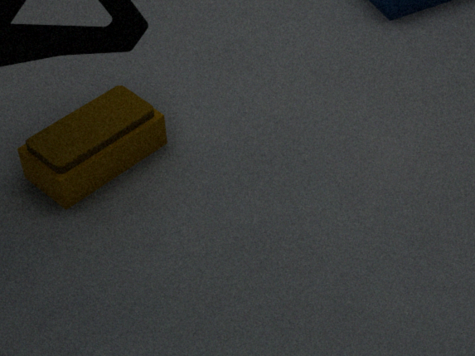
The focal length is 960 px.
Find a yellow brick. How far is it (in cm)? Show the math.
Position in the image: (77, 156)
Edges: (33, 183), (152, 105)
Apparent span = √((152 - 33)² + (183 - 105)²) = 142 px
Physical span ≈ 6.8 cm
Distance from the camera = focal length · physical span / apparent span = 960 · 6.8 / 142 = 46.0 cm
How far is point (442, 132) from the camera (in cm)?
50.3
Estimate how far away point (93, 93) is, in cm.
51.0
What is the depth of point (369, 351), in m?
0.407
